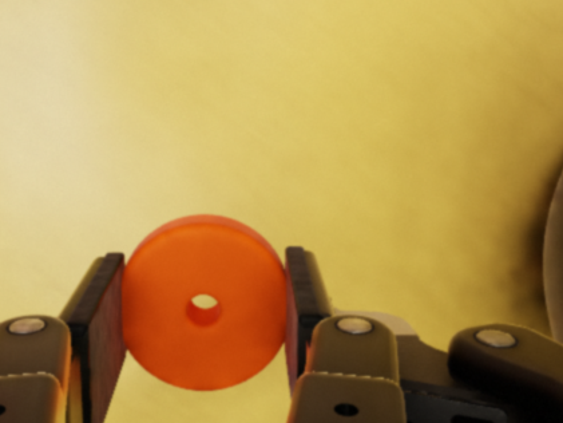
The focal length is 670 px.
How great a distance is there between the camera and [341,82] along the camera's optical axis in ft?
0.73

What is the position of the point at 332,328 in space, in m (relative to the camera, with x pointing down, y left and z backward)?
(0.017, -0.007, -0.097)

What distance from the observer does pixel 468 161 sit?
23.2 cm

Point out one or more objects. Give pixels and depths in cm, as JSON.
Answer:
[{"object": "orange ring disc", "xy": [244, 312], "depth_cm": 13.7}]

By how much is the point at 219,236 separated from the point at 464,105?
12.7cm

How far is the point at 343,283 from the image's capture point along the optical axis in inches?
9.44

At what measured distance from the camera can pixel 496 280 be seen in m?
0.24

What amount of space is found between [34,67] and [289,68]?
0.278 ft

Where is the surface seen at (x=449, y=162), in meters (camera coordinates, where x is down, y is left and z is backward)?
(-0.017, -0.057, -0.232)

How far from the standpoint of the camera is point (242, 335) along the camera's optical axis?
13.8cm

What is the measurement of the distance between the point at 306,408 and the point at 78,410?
0.161 feet

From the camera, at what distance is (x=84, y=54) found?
0.21m

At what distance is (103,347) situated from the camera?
4.55 inches

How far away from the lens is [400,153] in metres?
0.23
